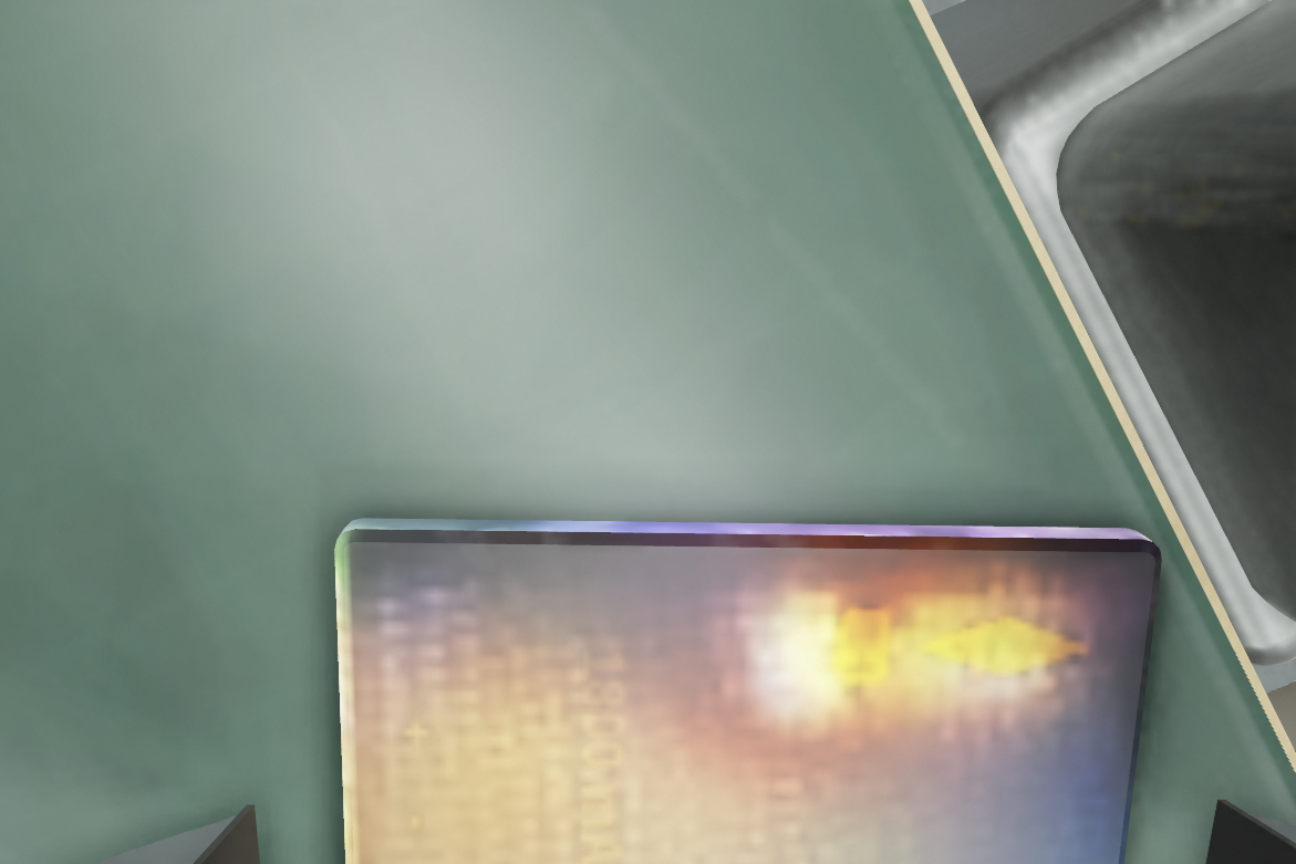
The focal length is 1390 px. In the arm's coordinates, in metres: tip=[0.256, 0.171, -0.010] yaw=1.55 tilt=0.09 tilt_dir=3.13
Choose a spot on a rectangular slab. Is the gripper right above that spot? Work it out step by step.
Rectangular slab: pixel (817, 677)
Going straight down, the gripper lands at: (732, 766)
Gap right in the picture ~ 0.008 m
Gap up in the picture ~ 0.008 m
Picture right, in the arm's axes = (cos(yaw), sin(yaw)) = (cos(1.55), sin(1.55)) = (0.021, 1.000)
Picture up, in the arm's axes = (-sin(yaw), cos(yaw)) = (-1.000, 0.021)
Move = gap right * picture right + gap up * picture up = 0.008 * (0.021, 1.000) + 0.008 * (-1.000, 0.021) = (-0.008, 0.008) m
New position = tip + move = (0.256, 0.171) + (-0.008, 0.008) = (0.248, 0.179) m
Length of the move = sqrt((-0.008)**2 + 0.008**2) = 0.011 m
Lined up (within 0.02 m)? 0.011 < 0.02, so yes
